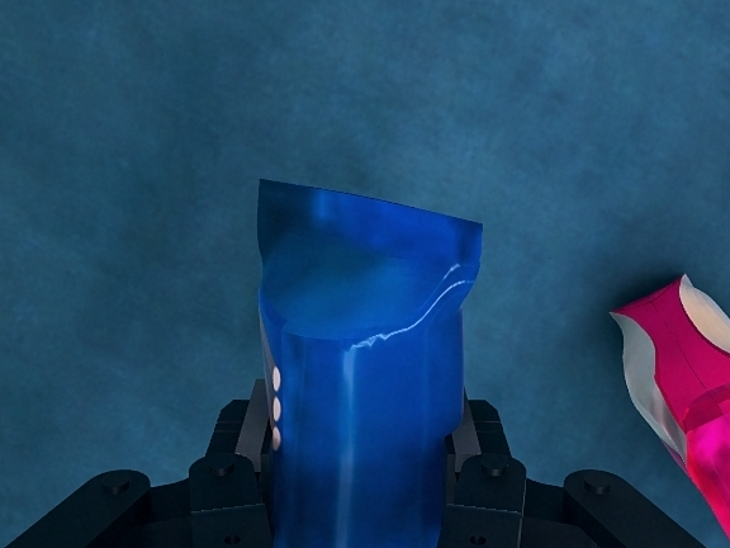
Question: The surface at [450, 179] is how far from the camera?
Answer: 30.0 centimeters.

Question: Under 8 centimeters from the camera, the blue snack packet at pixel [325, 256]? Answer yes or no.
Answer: No.

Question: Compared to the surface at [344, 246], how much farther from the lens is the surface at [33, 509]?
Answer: 15.0 centimeters.

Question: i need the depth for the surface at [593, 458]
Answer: 33.6 centimeters.

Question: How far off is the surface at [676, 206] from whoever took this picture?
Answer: 30.5 centimeters.

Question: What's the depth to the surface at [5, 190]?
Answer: 29.9 centimeters.

